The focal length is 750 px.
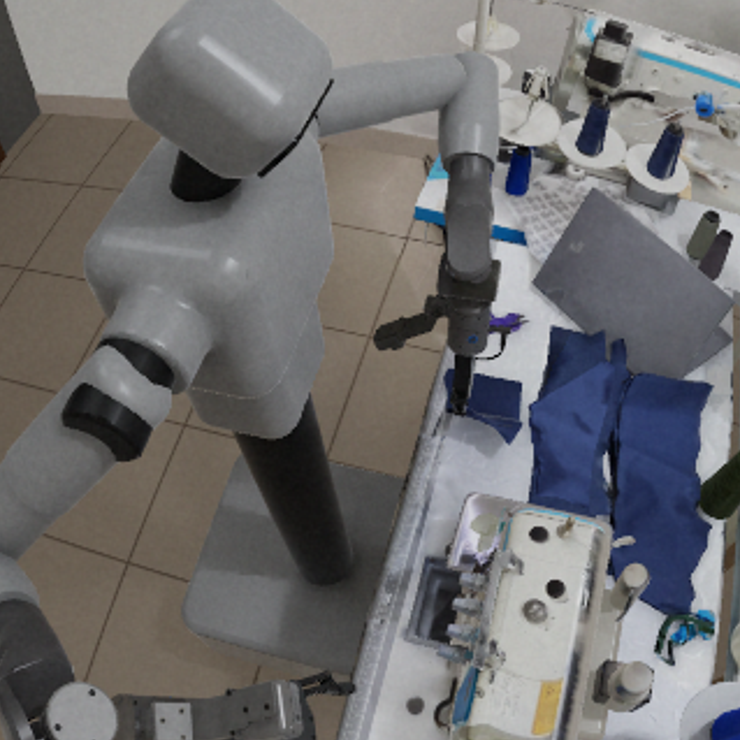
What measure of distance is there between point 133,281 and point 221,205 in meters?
0.112

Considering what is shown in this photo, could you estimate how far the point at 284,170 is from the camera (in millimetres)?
752

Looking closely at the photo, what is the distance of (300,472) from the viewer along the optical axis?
115.2cm

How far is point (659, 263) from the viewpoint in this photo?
1.184 m

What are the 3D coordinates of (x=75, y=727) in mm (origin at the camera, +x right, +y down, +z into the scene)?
(-228, 257, 487)

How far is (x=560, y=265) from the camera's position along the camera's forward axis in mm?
1320

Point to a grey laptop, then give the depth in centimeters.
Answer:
(613, 270), 124.7 centimeters

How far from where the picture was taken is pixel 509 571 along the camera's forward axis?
2.761 ft

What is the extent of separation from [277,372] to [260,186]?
0.667 feet

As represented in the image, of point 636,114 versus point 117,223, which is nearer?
point 117,223

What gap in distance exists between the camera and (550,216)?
1.474 metres

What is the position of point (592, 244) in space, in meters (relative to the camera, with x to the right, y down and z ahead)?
(0.387, -0.226, 1.269)

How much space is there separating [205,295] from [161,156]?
19.7cm

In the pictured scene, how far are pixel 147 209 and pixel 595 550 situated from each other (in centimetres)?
63.1

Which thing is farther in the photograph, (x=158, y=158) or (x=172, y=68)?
(x=158, y=158)

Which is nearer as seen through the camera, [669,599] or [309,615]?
[669,599]

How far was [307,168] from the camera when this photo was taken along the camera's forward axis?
0.778 metres

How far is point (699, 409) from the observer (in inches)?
46.60
